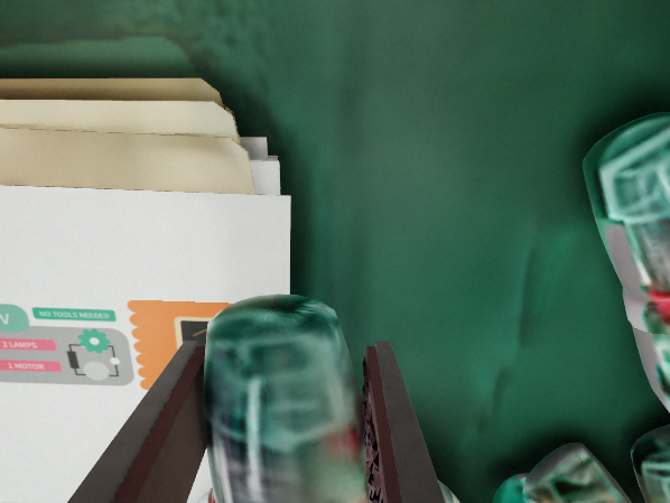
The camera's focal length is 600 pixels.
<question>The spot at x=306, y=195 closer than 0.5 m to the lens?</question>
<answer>yep</answer>
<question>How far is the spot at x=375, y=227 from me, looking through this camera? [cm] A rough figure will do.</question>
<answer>The depth is 20 cm.</answer>
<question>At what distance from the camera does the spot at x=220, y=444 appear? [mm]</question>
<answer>Close to 122 mm.</answer>
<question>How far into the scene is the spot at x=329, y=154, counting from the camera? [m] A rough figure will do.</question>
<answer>Roughly 0.19 m.</answer>
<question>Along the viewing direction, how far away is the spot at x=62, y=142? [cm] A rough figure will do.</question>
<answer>Depth: 17 cm.</answer>
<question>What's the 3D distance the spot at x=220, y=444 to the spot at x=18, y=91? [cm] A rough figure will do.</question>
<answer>Looks like 12 cm.</answer>
